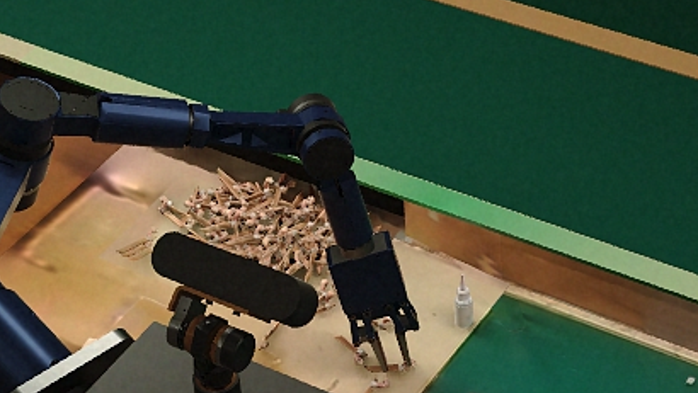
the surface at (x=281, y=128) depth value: 2.51 m.
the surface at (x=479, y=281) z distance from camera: 2.84 m.
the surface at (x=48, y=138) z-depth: 2.43 m.
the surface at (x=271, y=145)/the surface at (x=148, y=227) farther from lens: The surface at (x=148, y=227).
